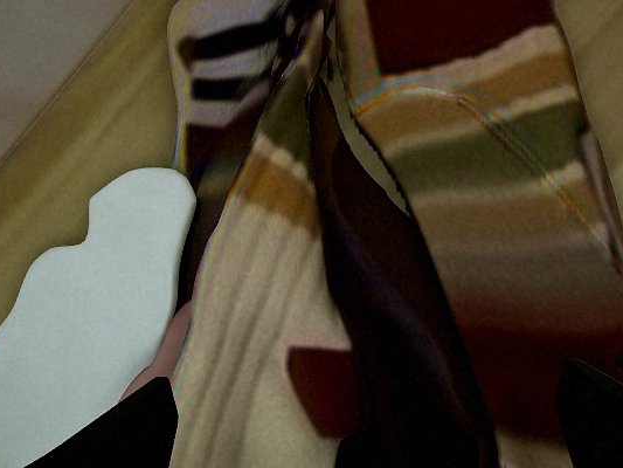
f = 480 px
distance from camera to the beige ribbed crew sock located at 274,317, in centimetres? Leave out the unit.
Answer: 17.5
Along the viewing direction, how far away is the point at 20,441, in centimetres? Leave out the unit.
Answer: 21.5
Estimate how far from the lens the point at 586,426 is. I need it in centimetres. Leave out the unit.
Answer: 9.5
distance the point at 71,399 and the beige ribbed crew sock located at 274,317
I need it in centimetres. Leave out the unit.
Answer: 10.8
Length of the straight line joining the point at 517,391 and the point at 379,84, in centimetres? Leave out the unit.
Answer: 12.9
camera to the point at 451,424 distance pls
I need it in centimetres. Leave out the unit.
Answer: 17.8
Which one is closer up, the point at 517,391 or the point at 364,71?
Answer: point at 517,391
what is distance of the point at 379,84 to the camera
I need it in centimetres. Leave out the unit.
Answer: 19.7
